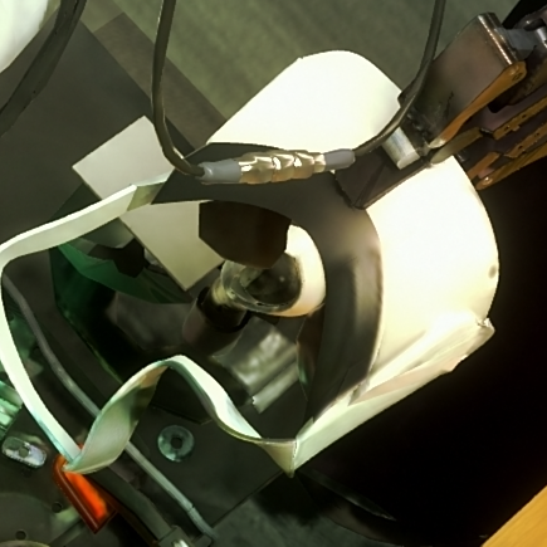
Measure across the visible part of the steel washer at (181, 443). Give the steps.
Actual span ~ 2.1 cm
Endpoints: (157, 443), (194, 443)
Span in pixels = 194 - 157 = 37 px
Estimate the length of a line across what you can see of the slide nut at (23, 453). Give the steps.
Actual span ~ 2.4 cm
Endpoints: (2, 444), (43, 462)
Span in pixels = sqrt((43 - 2)**2 + (462 - 444)**2) = 45 px
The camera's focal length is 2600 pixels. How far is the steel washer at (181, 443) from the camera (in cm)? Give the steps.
Depth = focal length * actual span / span in pixels = 2600 * 2.1 / 37 = 147.6 cm
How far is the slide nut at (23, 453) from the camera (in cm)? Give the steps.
Depth = focal length * actual span / span in pixels = 2600 * 2.4 / 45 = 138.7 cm
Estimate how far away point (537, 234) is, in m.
1.983
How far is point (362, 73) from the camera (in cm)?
116.1
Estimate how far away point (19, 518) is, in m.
1.388
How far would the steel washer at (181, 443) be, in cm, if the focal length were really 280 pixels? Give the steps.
Depth = focal length * actual span / span in pixels = 280 * 2.1 / 37 = 15.9 cm
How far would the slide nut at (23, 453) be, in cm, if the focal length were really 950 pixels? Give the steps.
Depth = focal length * actual span / span in pixels = 950 * 2.4 / 45 = 50.7 cm
